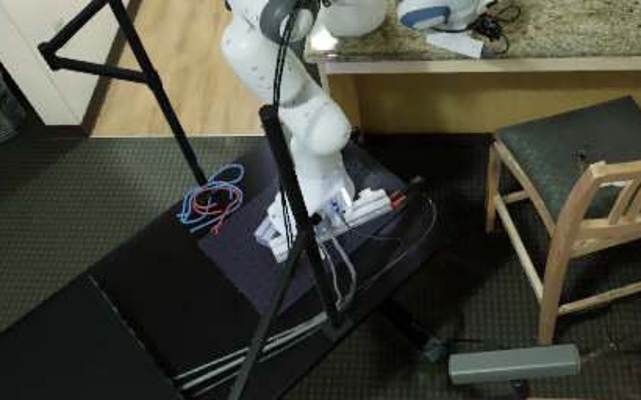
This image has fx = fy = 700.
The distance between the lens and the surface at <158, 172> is 2.9 m.
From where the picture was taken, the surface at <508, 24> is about 1.8 m away.
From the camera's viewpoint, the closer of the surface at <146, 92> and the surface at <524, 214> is the surface at <524, 214>.
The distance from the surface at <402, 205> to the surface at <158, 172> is 1.4 m.
